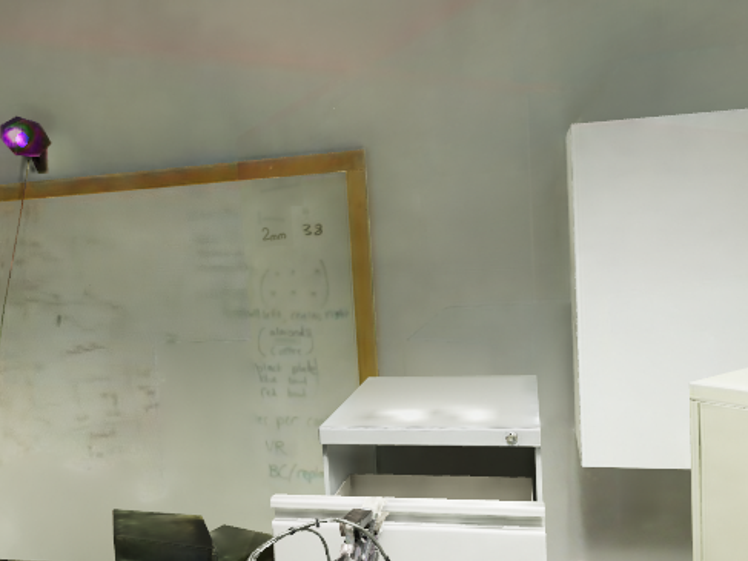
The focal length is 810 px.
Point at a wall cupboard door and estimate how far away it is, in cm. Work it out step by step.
Pixel: (668, 315)
Opposite edges: (668, 115), (679, 468)
Size in pixels = √((679 - 668)² + (468 - 115)²) = 353 px
True size ≈ 75.6 cm
Depth = focal length × true size / size in pixels = 810 × 75.6 / 353 = 173.5 cm
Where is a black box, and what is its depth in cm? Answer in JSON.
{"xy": [171, 554], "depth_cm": 175.5}
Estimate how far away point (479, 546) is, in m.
1.09
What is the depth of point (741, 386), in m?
1.15
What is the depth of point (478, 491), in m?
1.54
